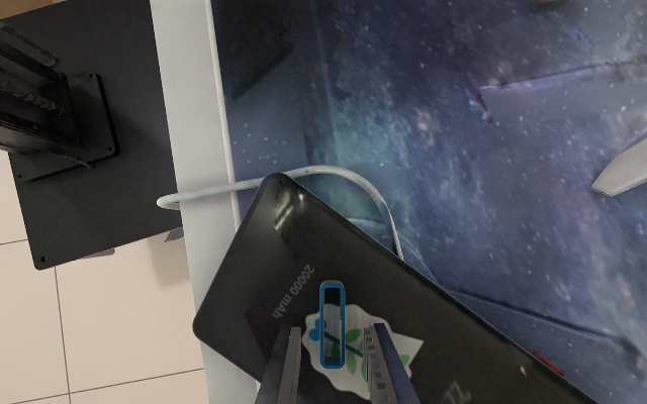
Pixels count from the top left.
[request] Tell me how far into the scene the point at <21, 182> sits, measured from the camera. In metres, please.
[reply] 0.589 m
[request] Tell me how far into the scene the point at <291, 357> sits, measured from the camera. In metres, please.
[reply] 0.088 m
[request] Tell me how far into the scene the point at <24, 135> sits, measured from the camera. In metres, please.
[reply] 0.460 m
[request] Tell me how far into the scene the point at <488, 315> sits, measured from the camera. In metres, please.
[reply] 0.155 m
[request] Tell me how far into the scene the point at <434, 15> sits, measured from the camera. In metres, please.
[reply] 0.168 m
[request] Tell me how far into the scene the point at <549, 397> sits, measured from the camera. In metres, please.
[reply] 0.121 m
